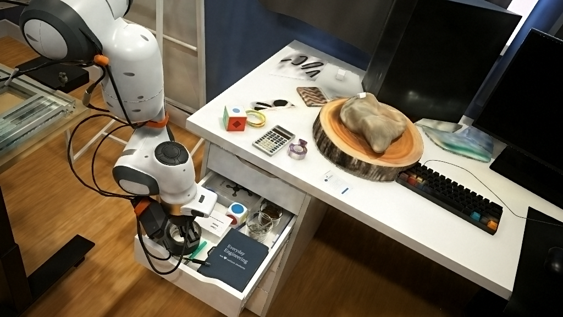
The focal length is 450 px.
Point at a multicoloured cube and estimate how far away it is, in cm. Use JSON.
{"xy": [237, 122], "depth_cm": 129.1}
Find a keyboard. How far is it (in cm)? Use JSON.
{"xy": [457, 204], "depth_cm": 124.6}
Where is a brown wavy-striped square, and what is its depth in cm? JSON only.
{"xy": [314, 99], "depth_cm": 152.0}
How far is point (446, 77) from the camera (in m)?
1.48
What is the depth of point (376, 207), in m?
1.21
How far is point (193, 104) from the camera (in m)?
2.23
